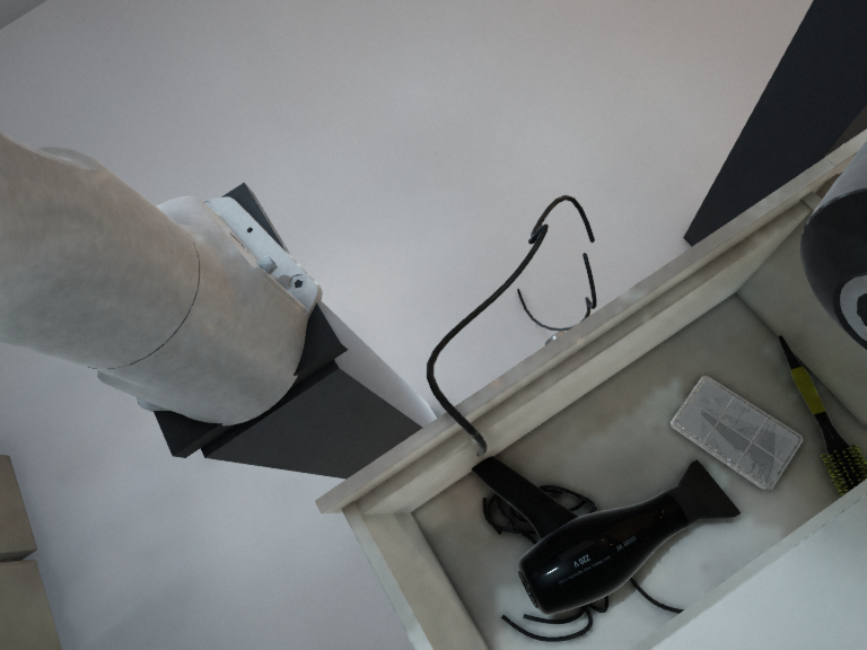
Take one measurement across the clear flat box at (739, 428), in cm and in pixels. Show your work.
Actual size ≈ 7.7 cm
Edges: (719, 459), (754, 406)
Size in pixels = √((754 − 719)² + (459 − 406)²) = 64 px
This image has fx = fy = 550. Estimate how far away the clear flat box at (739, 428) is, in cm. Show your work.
Depth = focal length × actual size ÷ size in pixels = 550 × 7.7 ÷ 64 = 66.2 cm
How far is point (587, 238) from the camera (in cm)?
142.8
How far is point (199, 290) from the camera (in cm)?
35.3
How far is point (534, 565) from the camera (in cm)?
59.1
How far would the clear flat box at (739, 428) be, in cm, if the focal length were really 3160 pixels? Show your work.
Depth = focal length × actual size ÷ size in pixels = 3160 × 7.7 ÷ 64 = 380.2 cm
